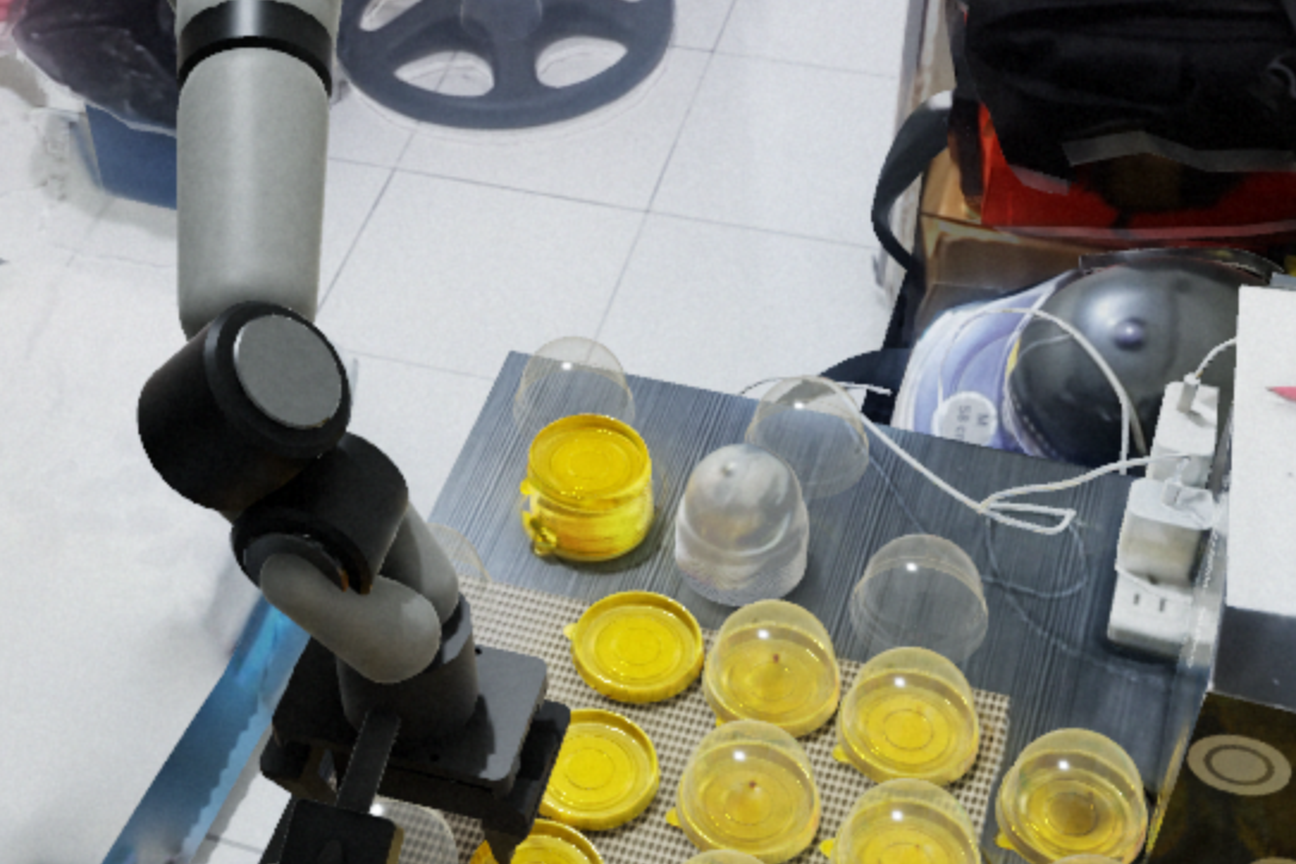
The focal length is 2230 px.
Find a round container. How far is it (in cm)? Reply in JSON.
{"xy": [910, 824], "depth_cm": 101.3}
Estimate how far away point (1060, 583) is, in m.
1.174
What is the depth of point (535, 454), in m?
1.218
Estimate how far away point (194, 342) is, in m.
0.815
